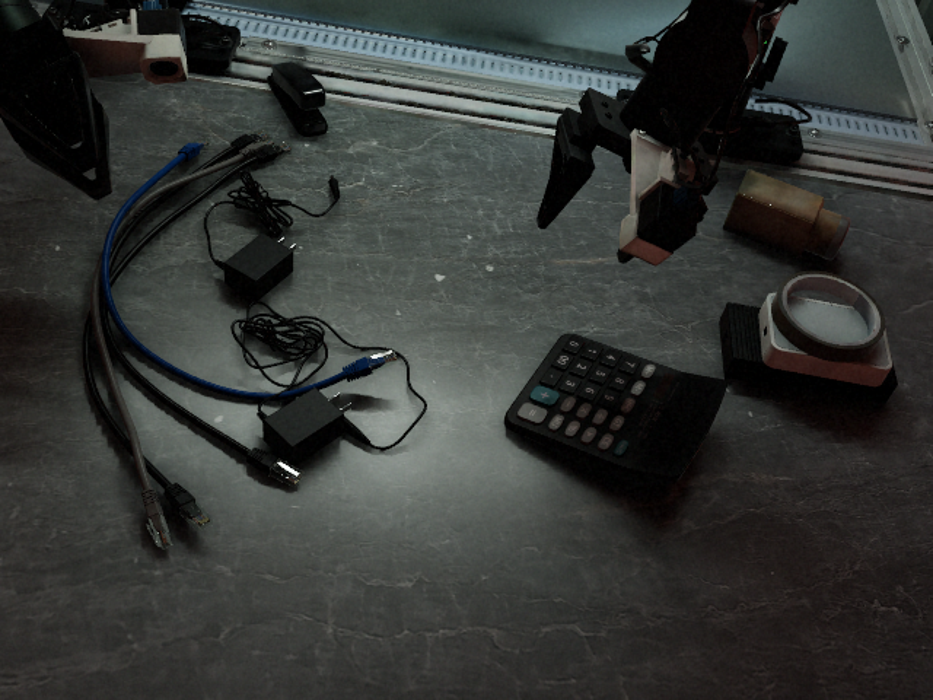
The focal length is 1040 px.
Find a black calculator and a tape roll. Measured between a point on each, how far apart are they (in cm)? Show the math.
Black calculator: pixel (623, 403), depth ~ 81.8 cm
Tape roll: pixel (801, 333), depth ~ 84.2 cm
Gap in the image plane ~ 15.7 cm
Depth gap = 84.2 - 81.8 = 2.4 cm
Straight-line distance = sqrt(gap in the image plane**2 + depth gap**2) = sqrt(15.7**2 + 2.4**2) = 15.9 cm
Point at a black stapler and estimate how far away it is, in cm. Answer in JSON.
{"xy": [309, 121], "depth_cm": 103.5}
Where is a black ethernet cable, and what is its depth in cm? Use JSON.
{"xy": [295, 474], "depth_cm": 75.1}
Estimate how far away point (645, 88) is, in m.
0.723
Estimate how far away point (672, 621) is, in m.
0.724
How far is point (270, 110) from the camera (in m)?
1.056
